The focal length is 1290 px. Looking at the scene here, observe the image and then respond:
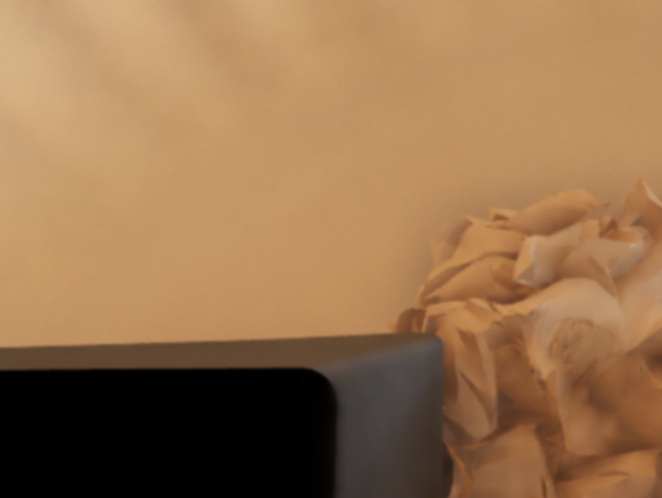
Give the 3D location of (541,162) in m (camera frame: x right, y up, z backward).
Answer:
(0.017, 0.007, -0.103)

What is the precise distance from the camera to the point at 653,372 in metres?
0.071

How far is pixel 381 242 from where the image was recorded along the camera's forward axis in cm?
10.2

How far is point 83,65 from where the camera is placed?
4.00 inches

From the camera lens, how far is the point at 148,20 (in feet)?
0.335

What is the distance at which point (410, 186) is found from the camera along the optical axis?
0.104 meters

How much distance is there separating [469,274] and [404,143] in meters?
0.029

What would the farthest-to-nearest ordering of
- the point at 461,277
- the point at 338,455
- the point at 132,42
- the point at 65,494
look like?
the point at 132,42 > the point at 461,277 > the point at 65,494 > the point at 338,455

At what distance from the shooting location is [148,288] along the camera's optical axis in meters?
0.103

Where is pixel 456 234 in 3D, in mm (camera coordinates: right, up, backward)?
(8, 1, -82)

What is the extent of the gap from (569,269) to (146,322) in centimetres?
4.1

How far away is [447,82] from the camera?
10.5 centimetres

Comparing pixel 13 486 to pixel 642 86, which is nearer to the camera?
pixel 13 486

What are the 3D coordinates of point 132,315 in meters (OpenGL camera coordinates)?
(-0.015, -0.005, -0.102)

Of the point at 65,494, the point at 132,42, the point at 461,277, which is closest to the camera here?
the point at 65,494

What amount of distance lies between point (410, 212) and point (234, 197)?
0.047 feet

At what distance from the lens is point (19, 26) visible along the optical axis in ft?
0.326

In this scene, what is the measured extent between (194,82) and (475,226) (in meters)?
0.032

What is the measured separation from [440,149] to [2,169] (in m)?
0.034

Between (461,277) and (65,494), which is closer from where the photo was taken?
(65,494)

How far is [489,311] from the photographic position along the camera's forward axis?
7.0 cm

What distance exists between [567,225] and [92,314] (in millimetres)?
42

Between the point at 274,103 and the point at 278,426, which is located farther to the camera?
the point at 274,103
